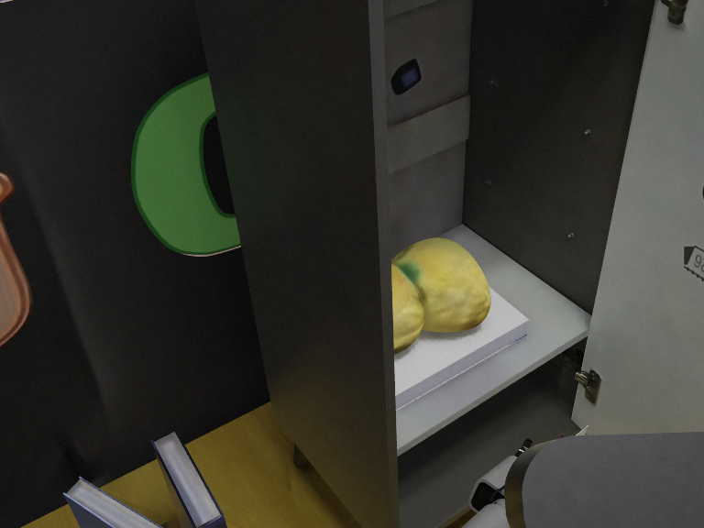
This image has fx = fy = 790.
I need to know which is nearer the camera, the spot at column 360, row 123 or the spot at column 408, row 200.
the spot at column 360, row 123
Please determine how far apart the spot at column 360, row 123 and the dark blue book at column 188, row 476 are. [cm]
around 58 cm
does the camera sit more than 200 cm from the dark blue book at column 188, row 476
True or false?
false
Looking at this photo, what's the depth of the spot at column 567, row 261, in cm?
around 109 cm
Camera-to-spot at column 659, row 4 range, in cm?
around 77 cm
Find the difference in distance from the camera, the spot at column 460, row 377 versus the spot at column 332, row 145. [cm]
around 33 cm
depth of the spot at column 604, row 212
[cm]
around 99 cm
